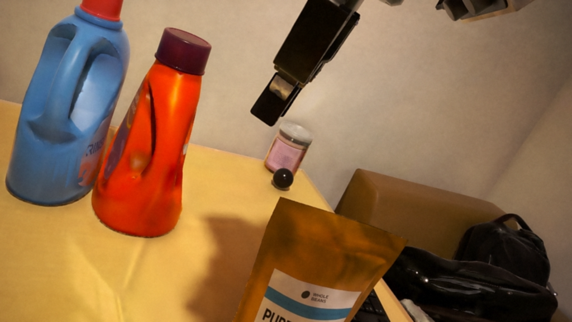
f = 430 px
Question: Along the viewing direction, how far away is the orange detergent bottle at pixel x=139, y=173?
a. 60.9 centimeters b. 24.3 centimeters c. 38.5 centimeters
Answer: a.

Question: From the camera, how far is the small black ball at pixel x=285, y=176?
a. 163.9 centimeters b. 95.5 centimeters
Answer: b.

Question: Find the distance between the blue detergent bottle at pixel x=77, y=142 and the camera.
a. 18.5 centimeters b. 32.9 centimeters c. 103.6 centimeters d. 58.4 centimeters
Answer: d.

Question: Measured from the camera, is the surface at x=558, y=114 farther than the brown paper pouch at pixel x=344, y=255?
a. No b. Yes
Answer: b.

